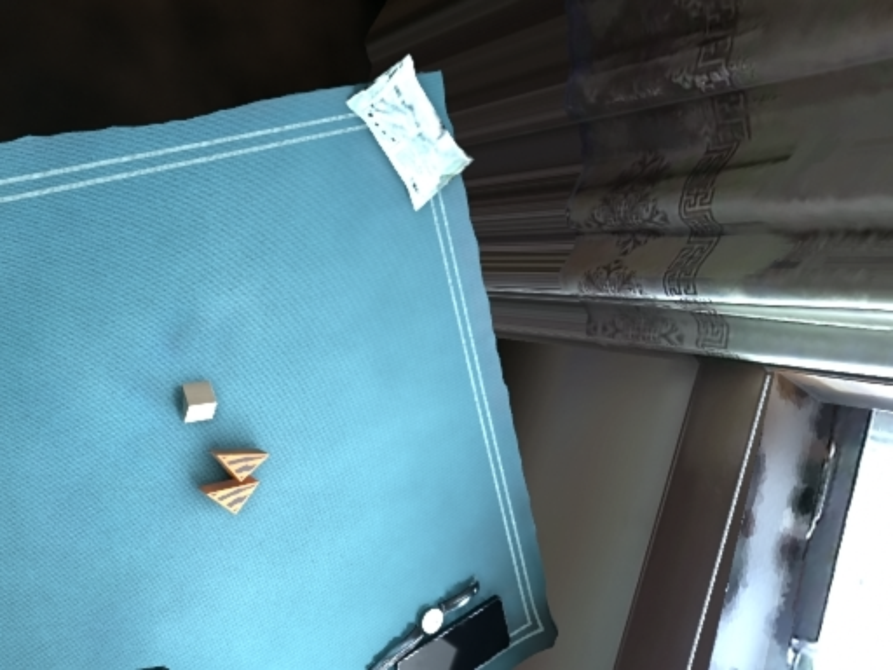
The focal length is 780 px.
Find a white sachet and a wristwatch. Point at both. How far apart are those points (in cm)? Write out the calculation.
White sachet: at (398, 136), depth: about 90.8 cm
Wristwatch: at (433, 616), depth: about 99.4 cm
Gap across the image: about 58.9 cm
Depth gap = 99.4 - 90.8 = 8.6 cm
Straight-line distance = sqrt(gap across the image^2 + depth gap^2) = sqrt(58.9^2 + 8.6^2) = 59.5 cm
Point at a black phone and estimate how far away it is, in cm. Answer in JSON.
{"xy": [480, 642], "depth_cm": 104.1}
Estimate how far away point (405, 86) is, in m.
0.905
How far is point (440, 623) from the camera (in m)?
1.001
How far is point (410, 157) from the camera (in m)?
0.920
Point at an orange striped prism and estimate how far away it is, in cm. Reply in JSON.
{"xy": [227, 496], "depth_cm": 80.6}
